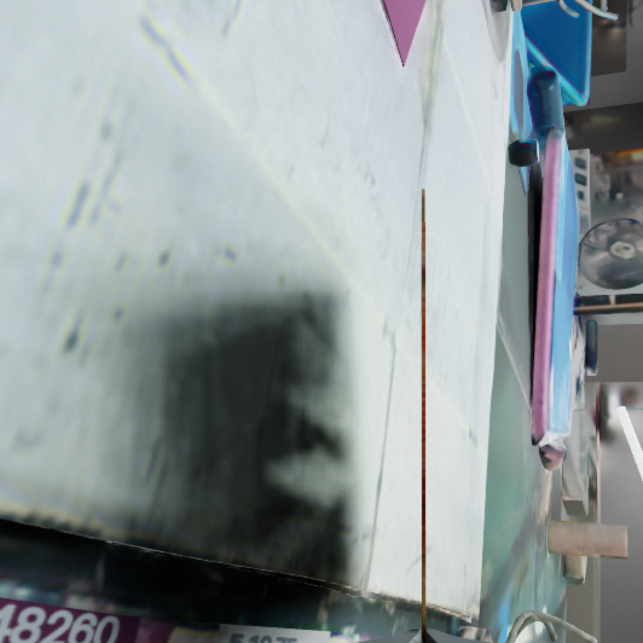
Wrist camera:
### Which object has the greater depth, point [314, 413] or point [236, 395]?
Point [314, 413], by depth.

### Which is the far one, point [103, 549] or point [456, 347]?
Point [456, 347].

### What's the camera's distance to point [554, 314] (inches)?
Close to 47.5 inches.

